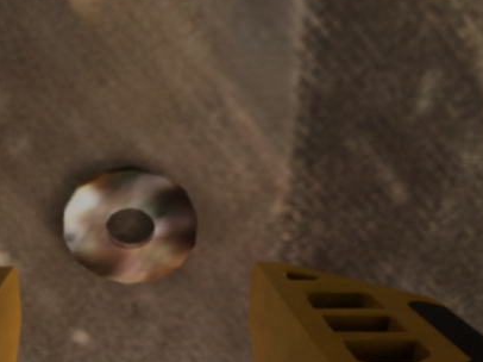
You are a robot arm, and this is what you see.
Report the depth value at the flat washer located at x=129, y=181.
18.9 centimetres
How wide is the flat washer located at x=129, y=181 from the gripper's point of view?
2.9 centimetres
